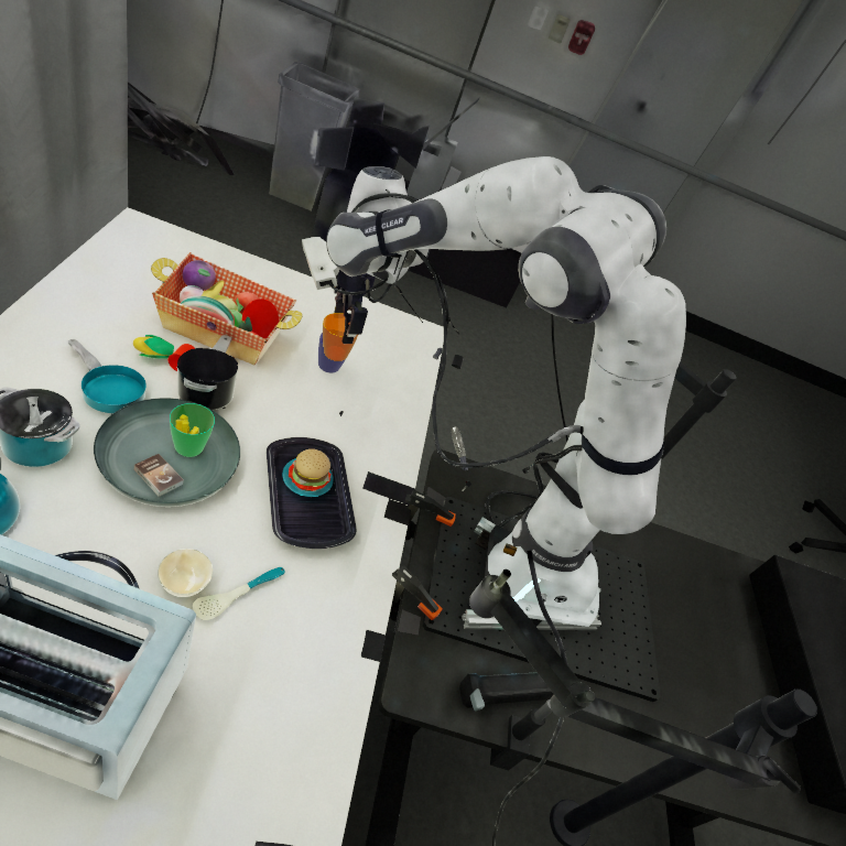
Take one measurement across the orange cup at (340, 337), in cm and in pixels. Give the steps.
Real span ≈ 10.1 cm
Opposite edges: (340, 312), (340, 361)
Span in the image = 361 - 312 = 49 px
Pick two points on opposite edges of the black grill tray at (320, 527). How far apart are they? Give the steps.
Real span ≈ 15.3 cm
Opposite edges: (269, 496), (349, 489)
Span in the image = sqrt((349 - 269)^2 + (496 - 489)^2) = 80 px
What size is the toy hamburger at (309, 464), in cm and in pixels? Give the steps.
Real span ≈ 7.9 cm
Opposite edges: (309, 449), (309, 491)
Span in the image = 491 - 449 = 42 px
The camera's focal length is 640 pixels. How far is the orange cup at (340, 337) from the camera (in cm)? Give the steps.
Depth = focal length * real span / span in the image = 640 * 10.1 / 49 = 131.9 cm
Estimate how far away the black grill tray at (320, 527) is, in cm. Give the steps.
Depth = focal length * real span / span in the image = 640 * 15.3 / 80 = 122.4 cm
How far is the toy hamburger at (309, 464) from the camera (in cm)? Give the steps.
Depth = focal length * real span / span in the image = 640 * 7.9 / 42 = 120.4 cm
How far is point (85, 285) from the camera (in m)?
1.424
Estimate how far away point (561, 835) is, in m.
0.944
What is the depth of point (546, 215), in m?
0.794
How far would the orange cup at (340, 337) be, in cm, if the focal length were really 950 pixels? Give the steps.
Depth = focal length * real span / span in the image = 950 * 10.1 / 49 = 195.8 cm
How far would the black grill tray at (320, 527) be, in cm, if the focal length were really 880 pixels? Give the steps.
Depth = focal length * real span / span in the image = 880 * 15.3 / 80 = 168.3 cm
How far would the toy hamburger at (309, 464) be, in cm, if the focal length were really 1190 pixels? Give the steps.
Depth = focal length * real span / span in the image = 1190 * 7.9 / 42 = 223.8 cm
